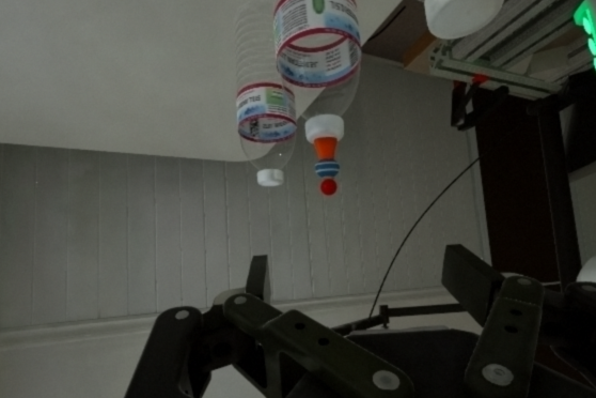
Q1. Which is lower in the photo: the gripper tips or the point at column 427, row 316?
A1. the point at column 427, row 316

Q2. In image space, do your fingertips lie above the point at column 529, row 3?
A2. no

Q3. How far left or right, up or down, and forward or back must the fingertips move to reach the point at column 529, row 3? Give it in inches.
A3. right by 10.0 in, up by 7.3 in, forward by 11.1 in

